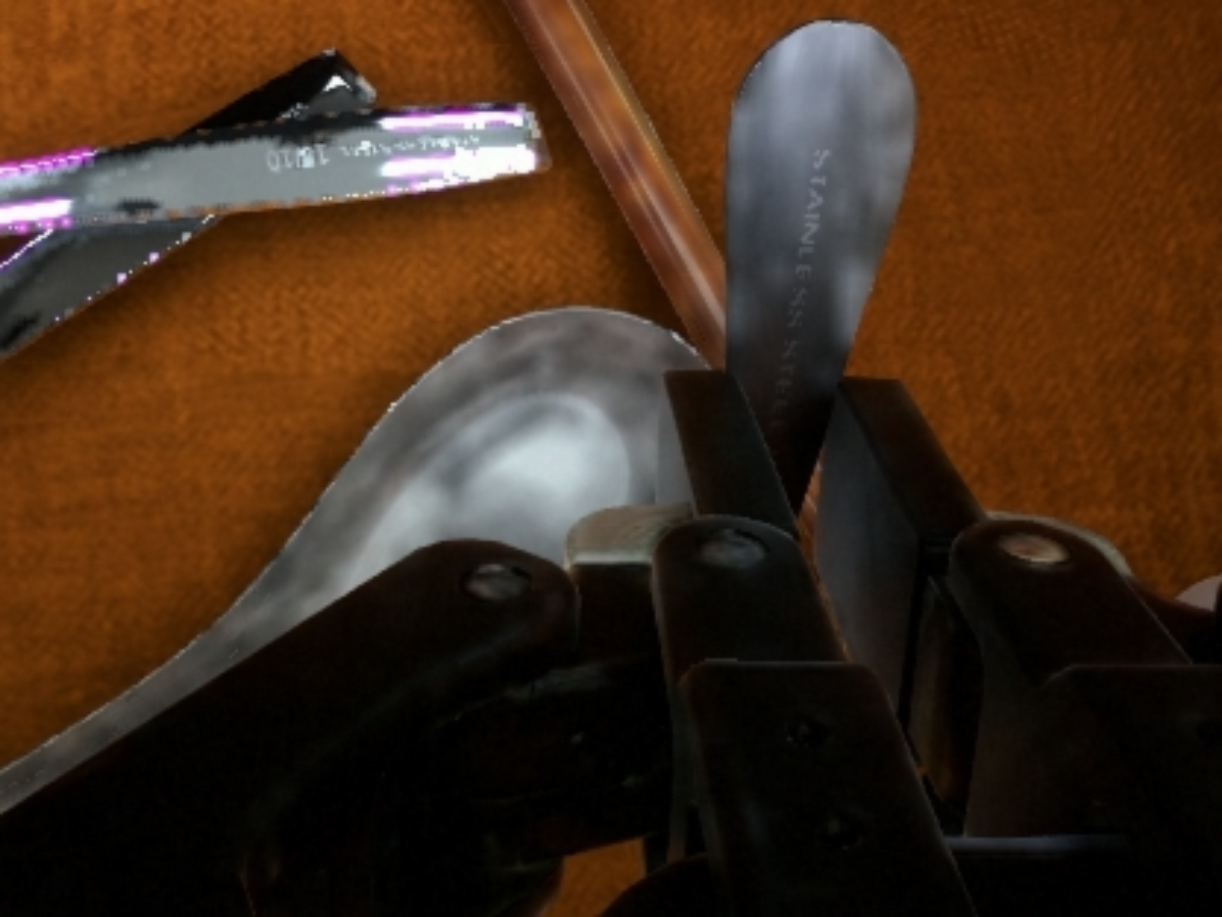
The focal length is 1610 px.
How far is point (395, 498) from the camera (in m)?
0.232
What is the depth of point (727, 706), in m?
0.094
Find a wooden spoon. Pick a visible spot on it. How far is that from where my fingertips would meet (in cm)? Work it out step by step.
Where the fingertips would meet: pixel (769, 467), depth ≈ 16.8 cm
Wooden spoon: pixel (553, 36), depth ≈ 25.4 cm
Forward = object depth − fingertip depth = 25.4 − 16.8 = 8.6 cm
Right of the fingertips ≈ -2.0 cm
Down from the fingertips ≈ -6.2 cm
Distance = √(forward² + right² + down²) = √(8.6² + (-2.0)² + (-6.2)²) = 10.8 cm
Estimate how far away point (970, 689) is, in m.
0.122
